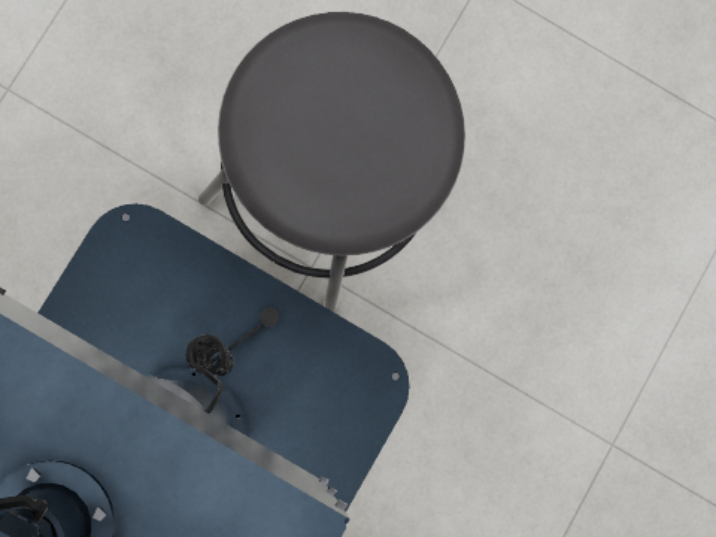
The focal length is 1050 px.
the spot at pixel [261, 355] depth (from camera): 153cm
sensor-to-stool at [312, 109] distance: 135cm
the spot at pixel [315, 161] camera depth: 134cm
